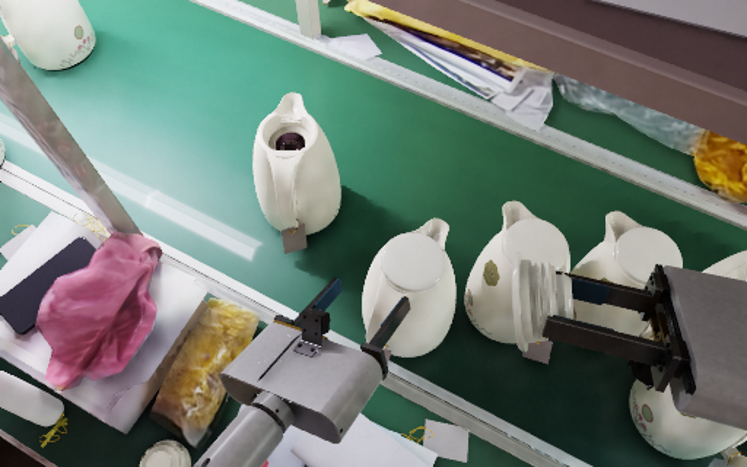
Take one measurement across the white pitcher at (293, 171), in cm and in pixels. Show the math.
Physical span ≈ 13.3 cm
Endpoints: (255, 183), (335, 159)
Span in pixels = √((335 − 255)² + (183 − 159)²) = 84 px
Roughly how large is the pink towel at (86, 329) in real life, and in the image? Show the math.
Physical span ≈ 23.9 cm
Endpoints: (49, 382), (151, 239)
Span in pixels = √((151 − 49)² + (382 − 239)²) = 176 px
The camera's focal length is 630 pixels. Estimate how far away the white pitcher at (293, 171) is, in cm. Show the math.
Depth = focal length × physical span ÷ span in pixels = 630 × 13.3 ÷ 84 = 99.8 cm
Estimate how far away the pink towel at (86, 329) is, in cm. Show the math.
Depth = focal length × physical span ÷ span in pixels = 630 × 23.9 ÷ 176 = 85.6 cm
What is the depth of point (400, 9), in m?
0.391
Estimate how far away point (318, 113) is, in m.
1.214
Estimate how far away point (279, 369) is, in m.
0.675
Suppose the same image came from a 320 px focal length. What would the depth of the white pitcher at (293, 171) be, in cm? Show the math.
Depth = focal length × physical span ÷ span in pixels = 320 × 13.3 ÷ 84 = 50.7 cm
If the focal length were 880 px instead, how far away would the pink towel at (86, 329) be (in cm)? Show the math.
Depth = focal length × physical span ÷ span in pixels = 880 × 23.9 ÷ 176 = 119.5 cm
